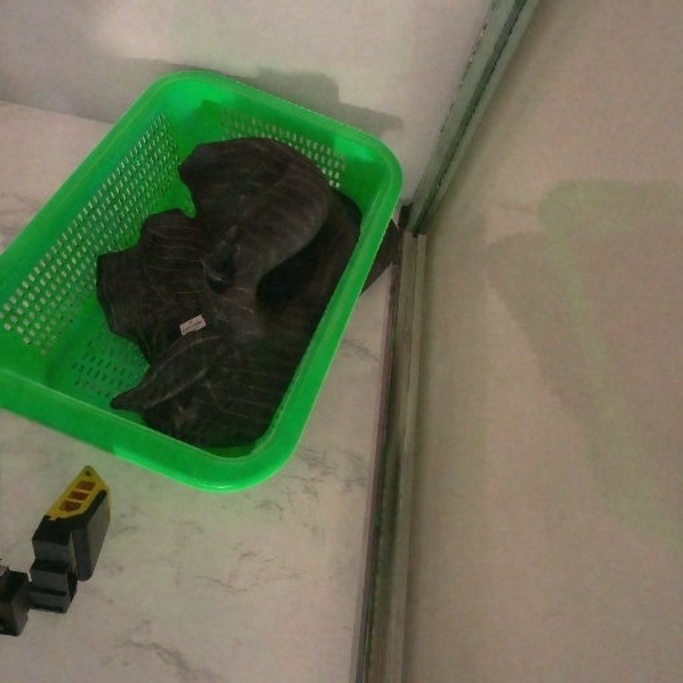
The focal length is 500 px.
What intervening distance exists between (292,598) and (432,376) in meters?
0.248

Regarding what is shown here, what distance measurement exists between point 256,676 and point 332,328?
0.271 meters

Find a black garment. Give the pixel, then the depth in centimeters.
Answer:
(259, 276), 40.5 centimeters

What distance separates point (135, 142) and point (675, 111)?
43.2 centimetres

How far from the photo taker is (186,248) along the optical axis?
1.535 feet

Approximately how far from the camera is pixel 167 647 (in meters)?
0.379

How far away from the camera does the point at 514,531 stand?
0.298 meters

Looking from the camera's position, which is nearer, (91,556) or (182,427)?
(91,556)

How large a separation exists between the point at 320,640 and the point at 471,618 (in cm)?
13.2

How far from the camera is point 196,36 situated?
483 mm

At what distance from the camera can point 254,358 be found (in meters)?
0.404

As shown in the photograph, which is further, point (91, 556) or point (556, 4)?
point (556, 4)

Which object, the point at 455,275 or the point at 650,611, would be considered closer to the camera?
the point at 650,611

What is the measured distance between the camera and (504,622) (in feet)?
0.949

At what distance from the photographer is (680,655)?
0.170 metres

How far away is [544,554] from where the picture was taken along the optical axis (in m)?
0.262

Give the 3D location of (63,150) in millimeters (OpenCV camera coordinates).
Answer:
(-313, -215, 564)

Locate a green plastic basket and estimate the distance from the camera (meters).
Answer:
(378, 192), 0.499 meters

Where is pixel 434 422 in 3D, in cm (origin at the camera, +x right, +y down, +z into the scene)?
(9.1, 7.9, 49.3)
